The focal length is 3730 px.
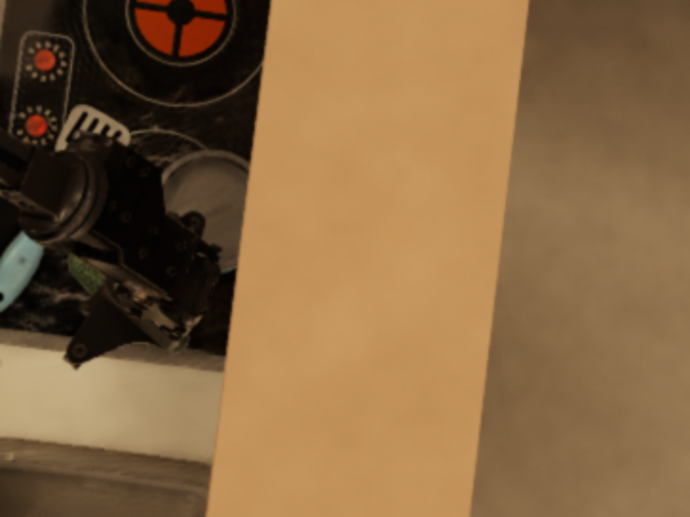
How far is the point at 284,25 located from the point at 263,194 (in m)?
0.076

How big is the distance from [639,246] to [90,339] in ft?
3.051

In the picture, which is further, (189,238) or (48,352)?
(48,352)

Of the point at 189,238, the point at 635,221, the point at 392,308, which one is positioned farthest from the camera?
the point at 635,221

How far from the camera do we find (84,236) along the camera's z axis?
1.781 meters

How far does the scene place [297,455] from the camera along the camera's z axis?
1.603 metres

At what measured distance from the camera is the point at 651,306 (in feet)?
9.105

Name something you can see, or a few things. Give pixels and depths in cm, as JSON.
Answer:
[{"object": "spatula", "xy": [25, 255], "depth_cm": 202.4}]

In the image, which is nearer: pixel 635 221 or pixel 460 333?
pixel 460 333

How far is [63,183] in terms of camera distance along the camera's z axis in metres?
1.753

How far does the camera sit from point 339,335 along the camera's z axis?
1614 millimetres

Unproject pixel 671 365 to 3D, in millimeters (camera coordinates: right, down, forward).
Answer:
(243, 80, 2770)

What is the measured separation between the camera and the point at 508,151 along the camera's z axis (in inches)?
64.39

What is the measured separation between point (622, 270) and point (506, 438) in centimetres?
15.4

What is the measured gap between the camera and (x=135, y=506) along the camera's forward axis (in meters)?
2.091

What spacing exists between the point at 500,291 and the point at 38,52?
77.9 centimetres

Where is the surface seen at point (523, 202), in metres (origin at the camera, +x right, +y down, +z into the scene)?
(0.133, -0.042, 2.776)

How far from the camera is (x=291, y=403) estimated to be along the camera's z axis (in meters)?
1.606
